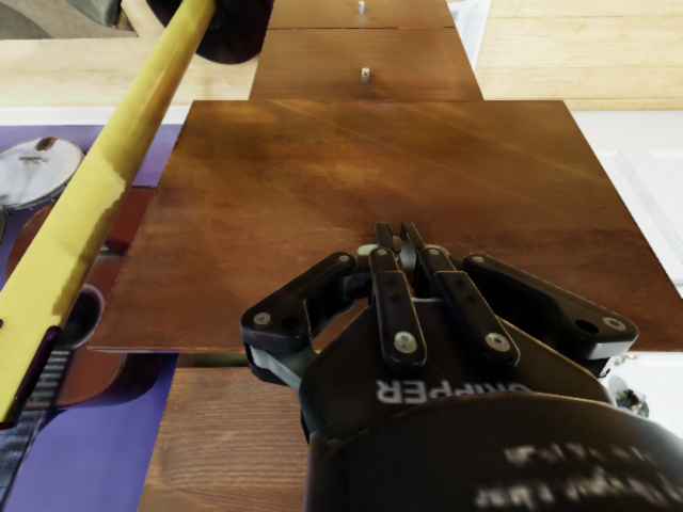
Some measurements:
Q: what depth is the surface at column 501, row 20 at
[A] 17.4 cm
[B] 8.2 cm
[C] 78.4 cm
[D] 36.9 cm
A: C
Q: The surface at column 158, row 421 to the surface at column 120, row 438, how far?
[A] 15.9 cm
[B] 7.7 cm
[C] 3.7 cm
A: B
Q: the camera and the surface at column 0, row 234 less than 30 cm apart?
[A] Yes
[B] No
A: B
